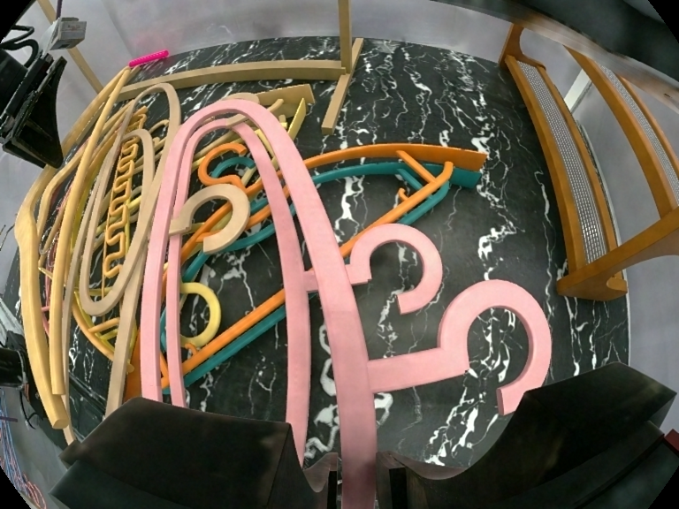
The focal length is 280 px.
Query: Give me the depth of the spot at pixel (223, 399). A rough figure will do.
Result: ~0.22 m.
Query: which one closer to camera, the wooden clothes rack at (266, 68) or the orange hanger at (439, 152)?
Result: The orange hanger.
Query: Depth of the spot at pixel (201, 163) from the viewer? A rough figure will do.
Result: ~0.26 m.
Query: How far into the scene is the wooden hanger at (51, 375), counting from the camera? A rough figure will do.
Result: ~0.09 m.
